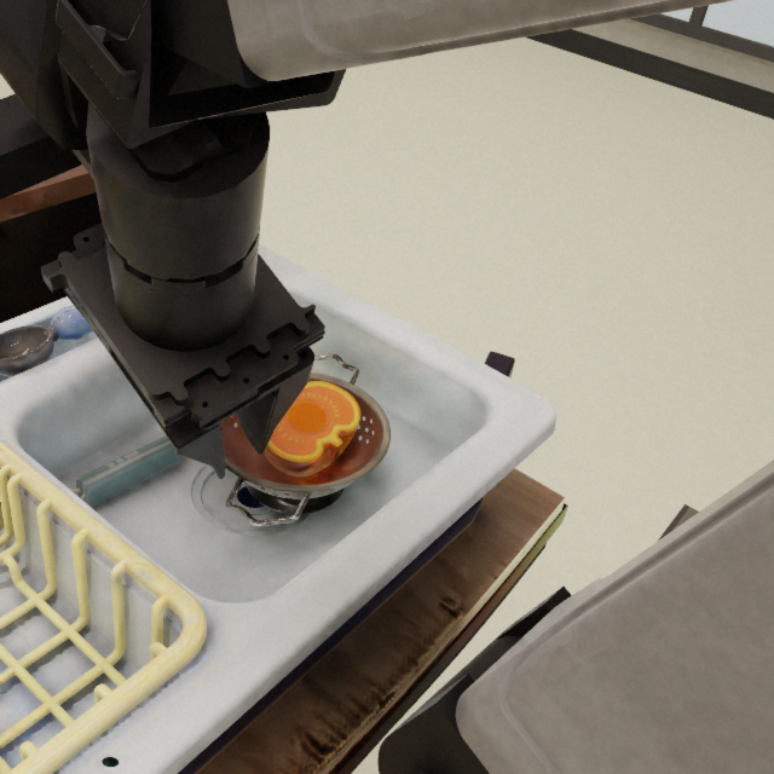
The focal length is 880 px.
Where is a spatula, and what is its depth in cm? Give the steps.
Pixel: (161, 455)
Edge pixels: (118, 458), (132, 487)
Size in the image = √((132 - 118)² + (487 - 458)²) = 32 px
Actual size ≈ 1.7 cm
Distance = focal length × actual size / size in the image = 880 × 1.7 / 32 = 46.8 cm
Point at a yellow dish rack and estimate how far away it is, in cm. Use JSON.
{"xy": [87, 729], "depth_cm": 29.9}
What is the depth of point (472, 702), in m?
0.24
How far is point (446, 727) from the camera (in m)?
0.25
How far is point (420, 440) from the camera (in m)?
0.54
